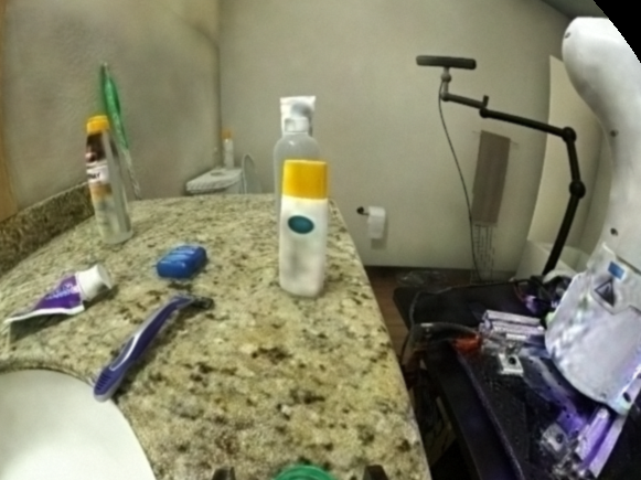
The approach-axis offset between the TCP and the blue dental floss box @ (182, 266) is 177 millimeters.
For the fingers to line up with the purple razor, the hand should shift 116 millimeters to the left.
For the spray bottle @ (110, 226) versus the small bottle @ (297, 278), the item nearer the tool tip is the small bottle.
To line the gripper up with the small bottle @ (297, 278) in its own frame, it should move 3 millimeters to the right and 78 millimeters up.
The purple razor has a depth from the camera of 148 millimeters.
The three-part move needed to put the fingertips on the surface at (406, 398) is 69 millimeters to the right, 7 millimeters up and 57 millimeters forward.
